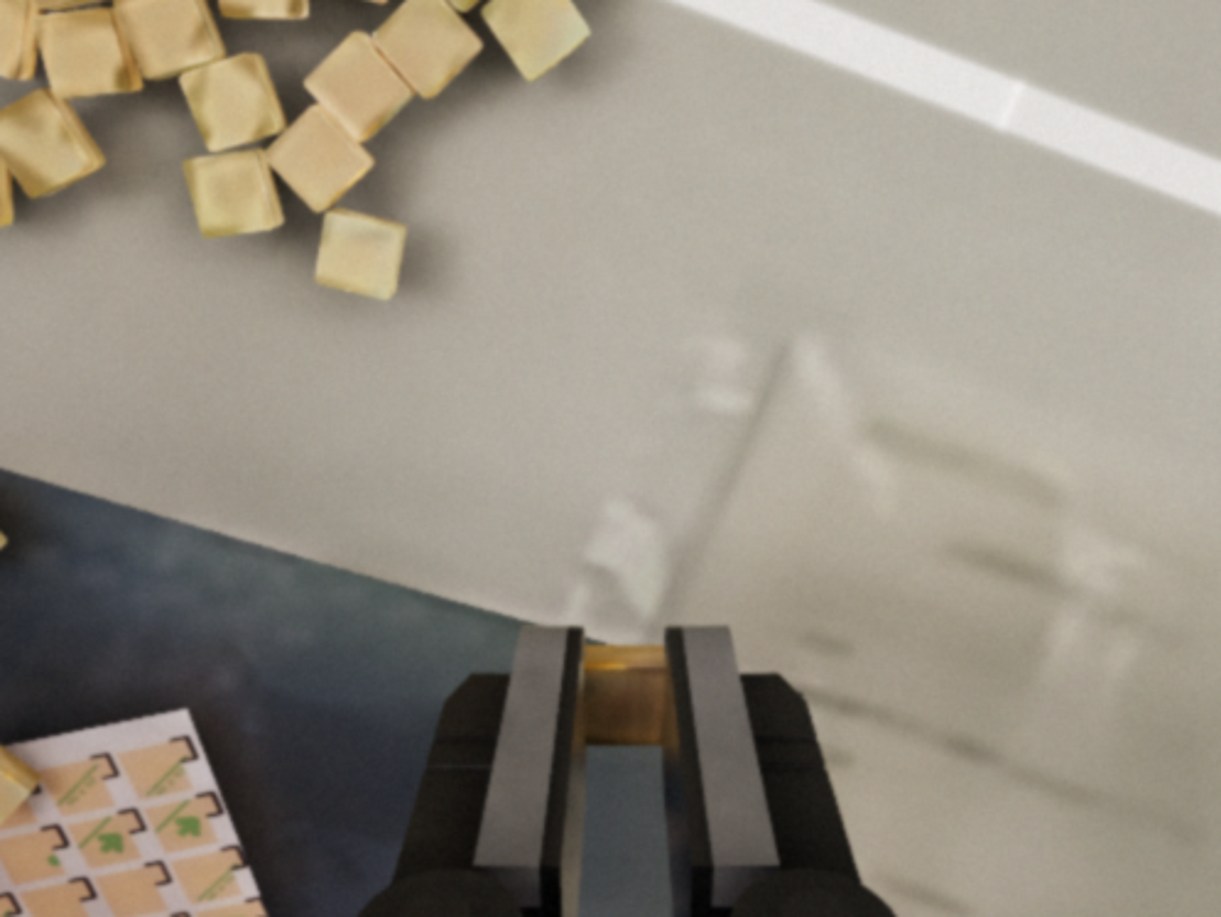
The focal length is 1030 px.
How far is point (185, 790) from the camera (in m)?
0.180
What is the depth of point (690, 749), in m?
0.091
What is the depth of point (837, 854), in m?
0.084
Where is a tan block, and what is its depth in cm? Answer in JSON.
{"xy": [239, 96], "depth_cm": 13.8}
